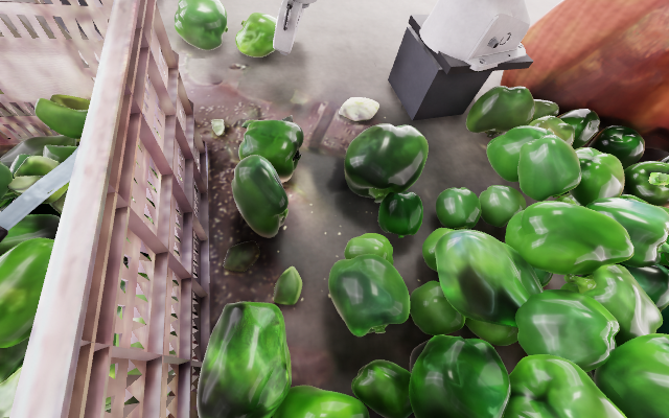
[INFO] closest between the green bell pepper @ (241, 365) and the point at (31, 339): The point at (31, 339).
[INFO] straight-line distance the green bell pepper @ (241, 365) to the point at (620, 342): 39.3 cm.
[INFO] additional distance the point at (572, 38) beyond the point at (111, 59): 42.3 cm.
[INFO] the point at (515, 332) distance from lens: 37.4 cm.
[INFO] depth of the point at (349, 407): 27.5 cm.
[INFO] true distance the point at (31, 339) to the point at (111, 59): 17.4 cm.
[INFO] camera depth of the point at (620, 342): 30.8 cm.
